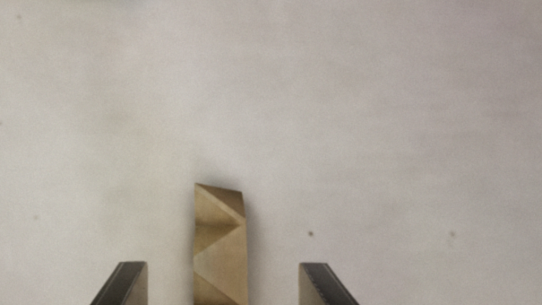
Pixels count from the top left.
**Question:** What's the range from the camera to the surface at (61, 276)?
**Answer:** 6.8 inches

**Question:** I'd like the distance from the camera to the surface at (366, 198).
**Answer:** 8.0 inches

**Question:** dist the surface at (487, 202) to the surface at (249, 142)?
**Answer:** 4.4 inches

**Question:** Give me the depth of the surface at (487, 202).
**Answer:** 8.3 inches

